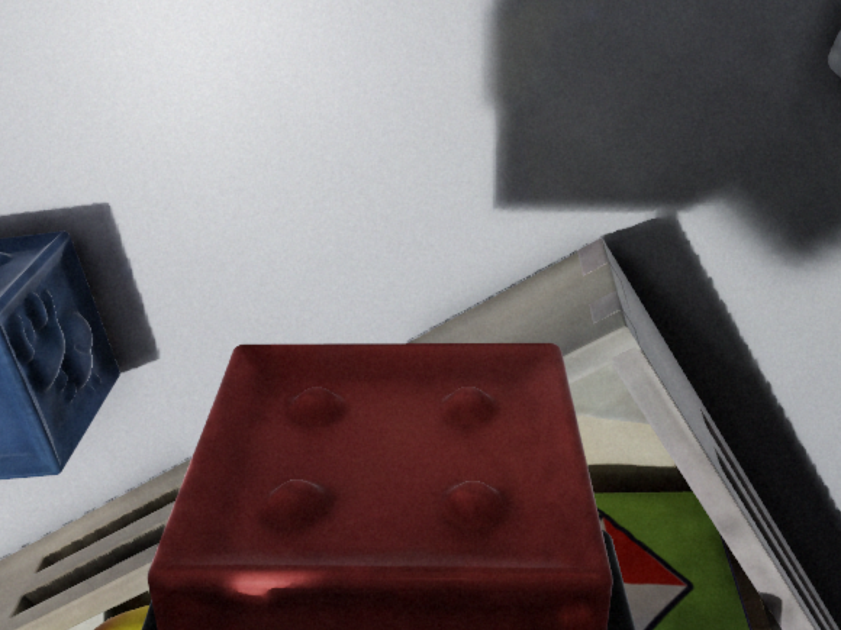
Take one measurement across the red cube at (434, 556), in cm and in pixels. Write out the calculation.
Actual size ~ 5.2 cm
Endpoints: (155, 556), (607, 556)
Apparent size = 607 - 155 = 452 px
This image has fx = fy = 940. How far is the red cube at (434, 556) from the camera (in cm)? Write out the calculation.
Depth = focal length * actual size / apparent size = 940 * 5.2 / 452 = 10.8 cm
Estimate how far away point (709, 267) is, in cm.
28.7
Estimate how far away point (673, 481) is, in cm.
32.3
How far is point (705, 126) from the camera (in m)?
0.266
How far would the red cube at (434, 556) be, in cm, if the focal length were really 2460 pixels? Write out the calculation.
Depth = focal length * actual size / apparent size = 2460 * 5.2 / 452 = 28.3 cm
